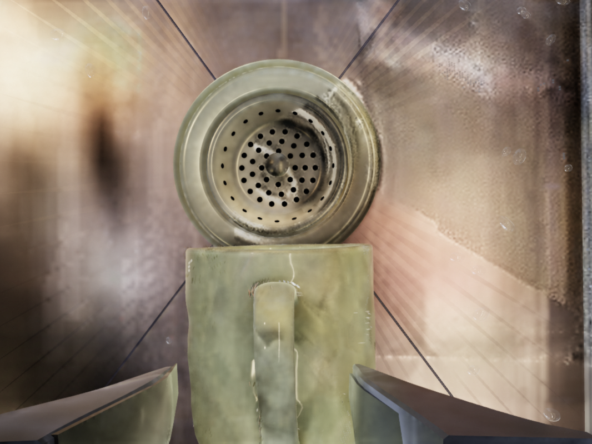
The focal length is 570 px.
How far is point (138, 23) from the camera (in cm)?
32.2
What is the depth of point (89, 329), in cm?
31.6
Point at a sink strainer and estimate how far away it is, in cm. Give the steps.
Position in the image: (284, 151)
Edge pixels: (206, 164), (348, 164)
Span in pixels = 348 - 206 = 142 px
Physical span ~ 8.1 cm
Distance from the camera = focal length * physical span / span in pixels = 570 * 8.1 / 142 = 32.5 cm
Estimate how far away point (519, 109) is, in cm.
30.6
